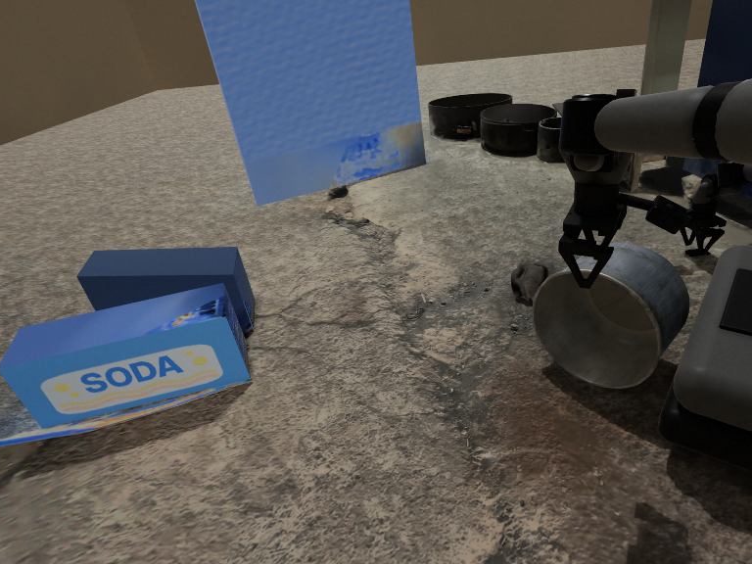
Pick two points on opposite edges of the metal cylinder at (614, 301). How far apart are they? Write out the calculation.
True size ≈ 29.0 cm
Endpoints: (568, 371), (649, 249)
Apparent size = √((649 - 568)² + (371 - 249)²) = 146 px
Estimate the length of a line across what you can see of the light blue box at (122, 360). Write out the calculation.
True size ≈ 23.2 cm
Endpoints: (110, 308), (134, 407)
Apparent size = √((134 - 110)² + (407 - 308)²) = 102 px
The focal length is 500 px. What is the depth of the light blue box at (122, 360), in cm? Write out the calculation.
Depth = focal length × true size / apparent size = 500 × 23.2 / 102 = 113.7 cm
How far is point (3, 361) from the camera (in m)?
1.038
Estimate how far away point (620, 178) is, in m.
0.639
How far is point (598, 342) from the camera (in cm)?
109.7
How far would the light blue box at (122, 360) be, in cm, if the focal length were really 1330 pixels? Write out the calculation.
Depth = focal length × true size / apparent size = 1330 × 23.2 / 102 = 302.5 cm
